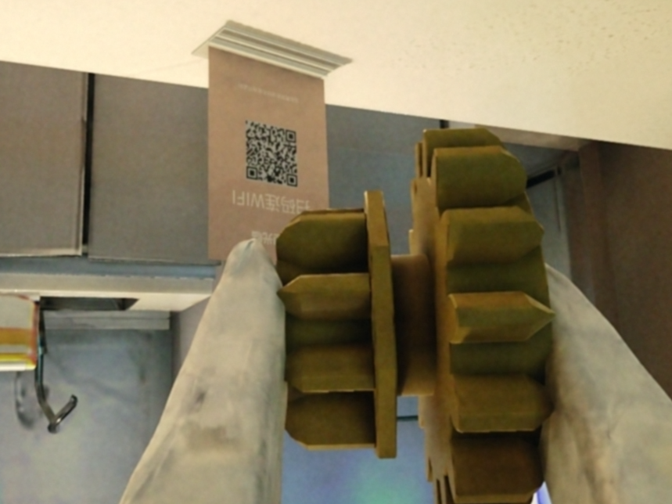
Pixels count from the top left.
The distance separating the spot at pixel (30, 297) and the sliding gear at (393, 311) is roughly 67.7in.
As far as I can tell, the sliding gear at (393, 311) is 4.0in from the camera.
As far as I can tell, the spot at pixel (150, 45) is 19.8in from the camera.
